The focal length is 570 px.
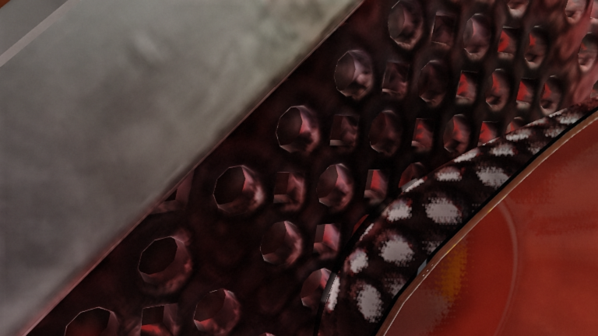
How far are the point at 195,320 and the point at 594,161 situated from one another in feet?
0.45

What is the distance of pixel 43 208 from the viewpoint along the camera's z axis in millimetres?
109

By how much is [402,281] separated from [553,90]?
15.6 cm

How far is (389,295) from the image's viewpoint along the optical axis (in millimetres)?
93

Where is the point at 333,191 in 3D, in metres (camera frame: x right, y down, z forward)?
(0.010, 0.007, 0.172)

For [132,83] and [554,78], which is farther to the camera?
[554,78]

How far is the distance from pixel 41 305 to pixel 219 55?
0.203 feet

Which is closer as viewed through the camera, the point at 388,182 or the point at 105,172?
the point at 105,172

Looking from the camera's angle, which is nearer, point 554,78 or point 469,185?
point 469,185

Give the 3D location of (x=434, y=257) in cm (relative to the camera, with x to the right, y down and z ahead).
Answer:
(2.2, 1.5, 9.4)

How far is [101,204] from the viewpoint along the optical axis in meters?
0.12

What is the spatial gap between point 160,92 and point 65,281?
0.04 m

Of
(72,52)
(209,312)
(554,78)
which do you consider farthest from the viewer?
(554,78)

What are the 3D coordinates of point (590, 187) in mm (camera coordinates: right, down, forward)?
(100, 7, 197)

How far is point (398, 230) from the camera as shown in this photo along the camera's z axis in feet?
0.40

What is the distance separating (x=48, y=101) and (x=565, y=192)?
6.69 inches

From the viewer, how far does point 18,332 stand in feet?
0.37

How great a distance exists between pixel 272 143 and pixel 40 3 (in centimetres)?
6.2

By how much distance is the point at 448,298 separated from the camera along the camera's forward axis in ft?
0.65

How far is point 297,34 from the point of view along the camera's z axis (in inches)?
5.17

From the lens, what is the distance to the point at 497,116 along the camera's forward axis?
198 mm

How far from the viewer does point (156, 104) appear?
116mm

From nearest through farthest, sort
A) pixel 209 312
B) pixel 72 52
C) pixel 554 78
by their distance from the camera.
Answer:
pixel 72 52 → pixel 209 312 → pixel 554 78
